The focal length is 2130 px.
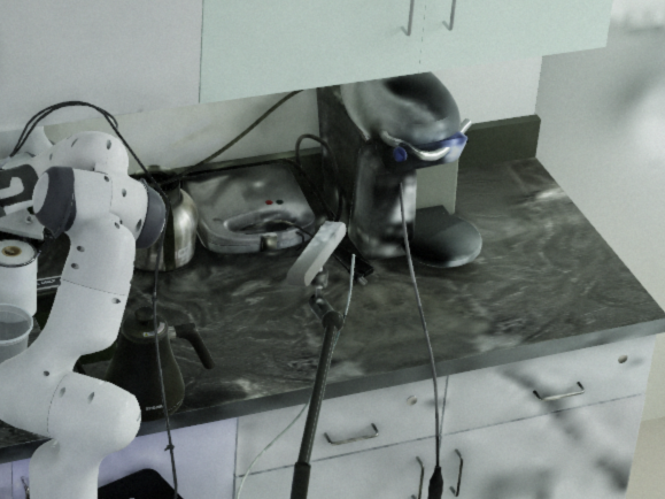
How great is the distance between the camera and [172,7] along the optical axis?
3.696 m

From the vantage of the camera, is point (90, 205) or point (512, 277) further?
point (512, 277)

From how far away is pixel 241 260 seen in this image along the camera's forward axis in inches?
166.57

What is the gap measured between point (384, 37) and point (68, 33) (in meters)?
0.601

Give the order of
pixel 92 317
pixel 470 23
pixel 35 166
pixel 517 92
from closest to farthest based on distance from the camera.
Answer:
pixel 92 317, pixel 35 166, pixel 470 23, pixel 517 92

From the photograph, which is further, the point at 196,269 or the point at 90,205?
the point at 196,269

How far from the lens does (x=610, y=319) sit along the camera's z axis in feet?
13.630

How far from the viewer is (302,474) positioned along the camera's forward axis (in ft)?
11.186

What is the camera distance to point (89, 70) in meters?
3.704

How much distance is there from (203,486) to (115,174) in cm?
75.6

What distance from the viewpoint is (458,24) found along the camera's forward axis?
394.7cm

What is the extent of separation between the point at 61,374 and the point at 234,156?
107.0cm

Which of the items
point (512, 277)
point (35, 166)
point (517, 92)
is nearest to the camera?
point (35, 166)

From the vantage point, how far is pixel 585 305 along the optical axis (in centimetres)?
418.6

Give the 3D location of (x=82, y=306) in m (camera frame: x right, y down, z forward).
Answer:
(-0.392, 0.089, 3.347)

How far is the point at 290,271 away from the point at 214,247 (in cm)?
61.0

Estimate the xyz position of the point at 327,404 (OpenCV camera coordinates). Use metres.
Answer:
(-0.009, 0.288, 3.980)

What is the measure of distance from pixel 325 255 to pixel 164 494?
552 mm

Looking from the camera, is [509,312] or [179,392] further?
[509,312]

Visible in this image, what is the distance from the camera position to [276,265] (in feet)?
13.865

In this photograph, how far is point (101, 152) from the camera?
3496mm

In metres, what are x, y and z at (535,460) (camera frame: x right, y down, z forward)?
(0.408, 0.423, 4.276)

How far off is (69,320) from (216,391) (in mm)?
593
